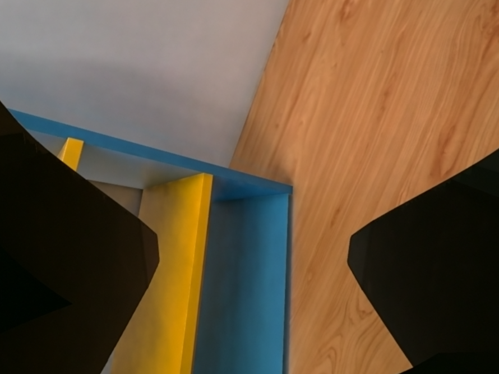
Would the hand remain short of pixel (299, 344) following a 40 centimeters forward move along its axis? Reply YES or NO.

NO

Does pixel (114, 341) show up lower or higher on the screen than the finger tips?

lower

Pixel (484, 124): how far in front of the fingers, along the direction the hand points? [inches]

approx. 5.9 inches

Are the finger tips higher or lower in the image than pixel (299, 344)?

higher

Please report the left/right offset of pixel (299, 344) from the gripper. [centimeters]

6.4 centimeters right

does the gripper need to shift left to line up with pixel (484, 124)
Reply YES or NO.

NO

